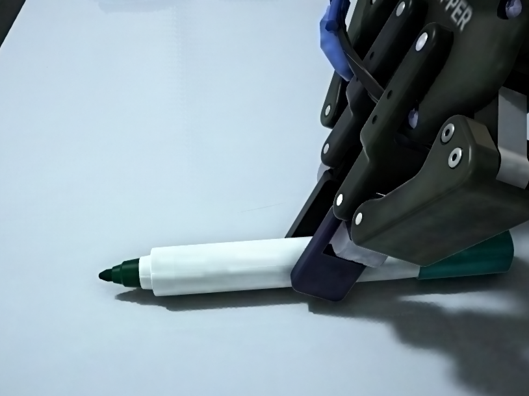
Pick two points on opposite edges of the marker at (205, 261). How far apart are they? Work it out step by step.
True span ≈ 1.8 cm
Endpoints: (204, 244), (208, 292)
Span in the image = √((208 - 204)² + (292 - 244)²) = 48 px
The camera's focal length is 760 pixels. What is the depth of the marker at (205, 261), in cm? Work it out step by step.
Distance from the camera = focal length × true span / span in the image = 760 × 1.8 / 48 = 28.5 cm
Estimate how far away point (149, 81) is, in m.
0.43
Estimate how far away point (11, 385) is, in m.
0.26
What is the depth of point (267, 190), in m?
0.34
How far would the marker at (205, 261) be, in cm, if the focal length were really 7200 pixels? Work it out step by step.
Distance from the camera = focal length × true span / span in the image = 7200 × 1.8 / 48 = 270.0 cm
